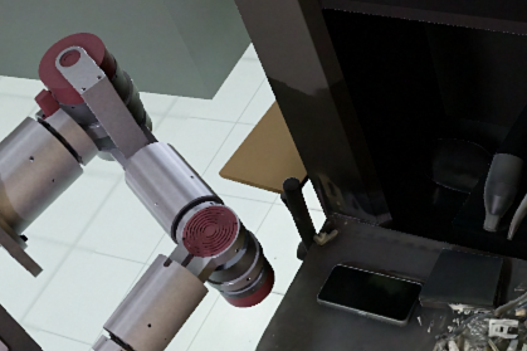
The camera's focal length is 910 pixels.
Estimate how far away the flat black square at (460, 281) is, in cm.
140.2
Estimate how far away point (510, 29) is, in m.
1.129
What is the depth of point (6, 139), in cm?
118.0
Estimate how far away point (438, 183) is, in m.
1.824
